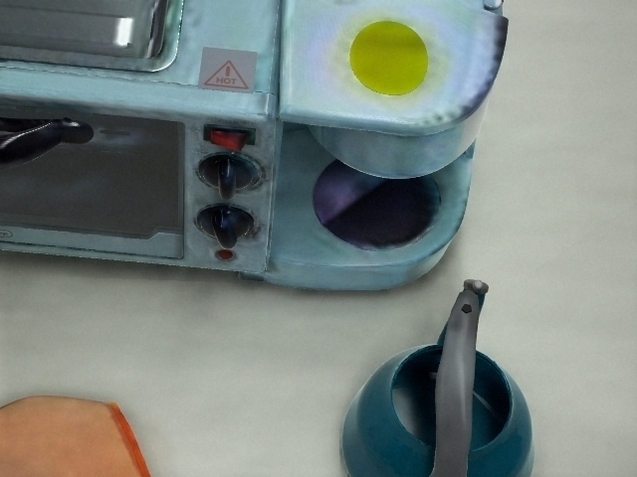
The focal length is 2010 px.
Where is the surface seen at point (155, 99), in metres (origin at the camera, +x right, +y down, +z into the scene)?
(-0.096, -0.082, 1.194)

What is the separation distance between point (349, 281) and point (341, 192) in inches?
2.42

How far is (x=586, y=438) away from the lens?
1.317 m

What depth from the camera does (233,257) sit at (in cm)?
132.3

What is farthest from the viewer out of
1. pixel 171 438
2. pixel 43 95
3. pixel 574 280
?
pixel 574 280

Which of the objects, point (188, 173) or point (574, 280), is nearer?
point (188, 173)

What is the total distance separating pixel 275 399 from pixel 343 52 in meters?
0.245

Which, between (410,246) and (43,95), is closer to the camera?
(43,95)

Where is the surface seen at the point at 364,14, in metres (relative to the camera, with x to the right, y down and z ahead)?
(0.028, -0.137, 1.233)

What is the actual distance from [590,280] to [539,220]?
0.059 m

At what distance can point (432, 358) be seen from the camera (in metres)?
1.318

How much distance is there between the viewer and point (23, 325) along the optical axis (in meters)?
1.338

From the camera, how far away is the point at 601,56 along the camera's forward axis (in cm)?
150.1

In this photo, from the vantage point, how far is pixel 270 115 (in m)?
1.195

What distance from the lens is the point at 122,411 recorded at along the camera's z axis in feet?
4.286

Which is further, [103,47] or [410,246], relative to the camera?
[410,246]

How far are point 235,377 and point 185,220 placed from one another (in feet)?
0.372

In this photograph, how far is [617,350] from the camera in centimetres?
135.7

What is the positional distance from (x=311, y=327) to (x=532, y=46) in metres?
0.302

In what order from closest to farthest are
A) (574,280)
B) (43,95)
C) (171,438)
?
1. (43,95)
2. (171,438)
3. (574,280)

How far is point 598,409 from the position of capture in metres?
1.329

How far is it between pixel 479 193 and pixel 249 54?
270 mm

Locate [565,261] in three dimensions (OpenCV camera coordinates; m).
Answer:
(0.171, 0.016, 1.395)
